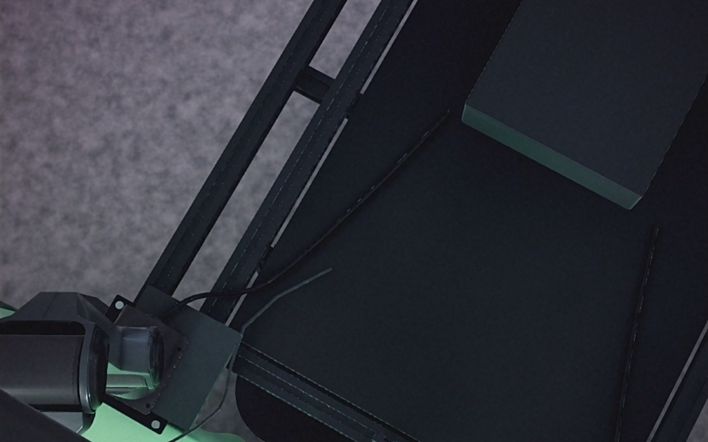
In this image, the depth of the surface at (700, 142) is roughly 1.55m.
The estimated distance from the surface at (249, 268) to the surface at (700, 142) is 0.56m.
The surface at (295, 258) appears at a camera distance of 1.52m.
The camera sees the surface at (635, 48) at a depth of 1.50m.
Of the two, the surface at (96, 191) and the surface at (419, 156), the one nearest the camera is the surface at (419, 156).
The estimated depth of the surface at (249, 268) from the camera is 1.50m.
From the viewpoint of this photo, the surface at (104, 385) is 1.04m away.
